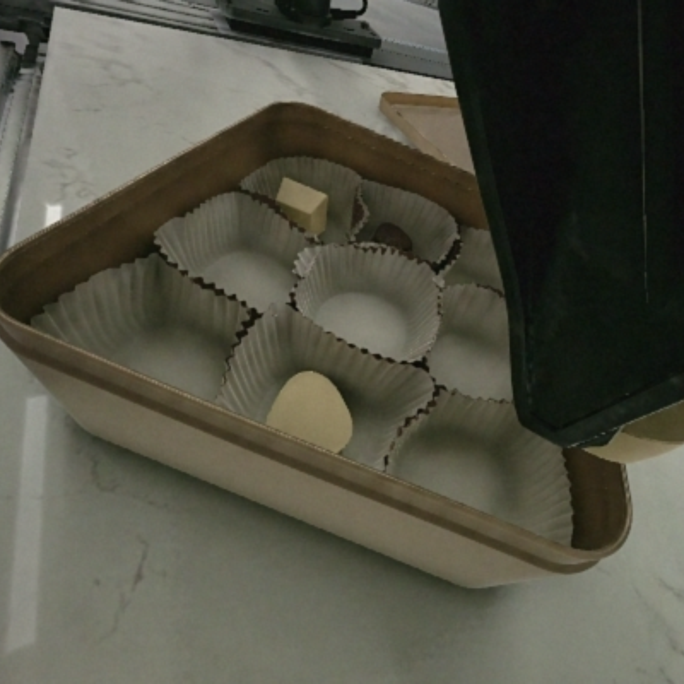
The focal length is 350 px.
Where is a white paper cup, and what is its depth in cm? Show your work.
Location: (430, 231)
Opposite edges: (352, 212), (456, 239)
Size in the image = √((456 − 352)² + (239 − 212)²) = 107 px
Real size ≈ 6.4 cm
Depth = focal length × real size / size in the image = 350 × 6.4 / 107 = 20.9 cm
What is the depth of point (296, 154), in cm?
22.1
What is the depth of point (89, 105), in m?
0.247
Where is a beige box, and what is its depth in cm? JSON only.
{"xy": [462, 541], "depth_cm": 9.2}
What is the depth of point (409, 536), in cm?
10.2
